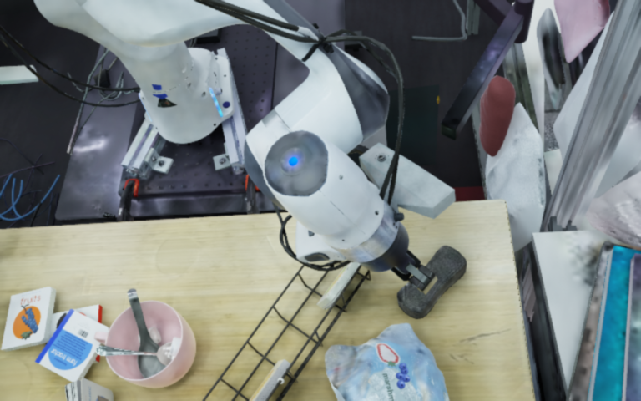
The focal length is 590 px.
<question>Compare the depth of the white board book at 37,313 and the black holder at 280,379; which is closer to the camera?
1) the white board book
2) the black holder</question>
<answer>2</answer>
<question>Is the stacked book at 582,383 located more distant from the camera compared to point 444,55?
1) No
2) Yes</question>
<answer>1</answer>
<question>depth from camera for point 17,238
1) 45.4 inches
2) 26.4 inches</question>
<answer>1</answer>
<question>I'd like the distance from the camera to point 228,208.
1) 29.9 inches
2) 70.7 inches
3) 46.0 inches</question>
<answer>3</answer>
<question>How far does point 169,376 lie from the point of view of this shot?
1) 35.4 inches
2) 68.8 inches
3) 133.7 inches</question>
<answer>1</answer>
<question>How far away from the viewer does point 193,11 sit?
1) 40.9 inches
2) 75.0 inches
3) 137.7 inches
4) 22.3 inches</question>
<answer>4</answer>
